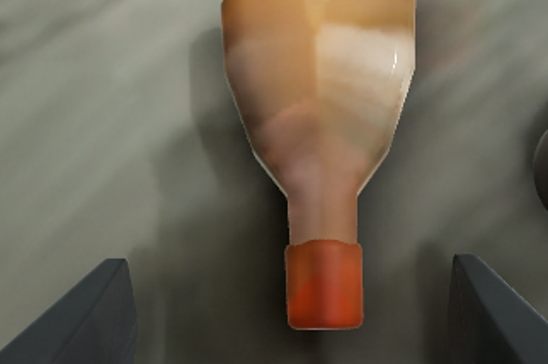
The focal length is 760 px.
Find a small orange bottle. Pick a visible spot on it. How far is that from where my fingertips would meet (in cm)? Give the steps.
Where the fingertips would meet: at (290, 288), depth ~ 11.1 cm
Small orange bottle: at (351, 41), depth ~ 12.8 cm
Ahead = object depth - fingertip depth = 12.8 - 11.1 = 1.7 cm
Right of the fingertips ~ 1.0 cm
Down from the fingertips ~ -3.7 cm
Straight-line distance = sqrt(ahead**2 + right**2 + down**2) = sqrt(1.7**2 + 1.0**2 + (-3.7)**2) = 4.2 cm
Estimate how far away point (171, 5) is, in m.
0.149
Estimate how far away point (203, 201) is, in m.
0.136
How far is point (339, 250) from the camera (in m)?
0.119
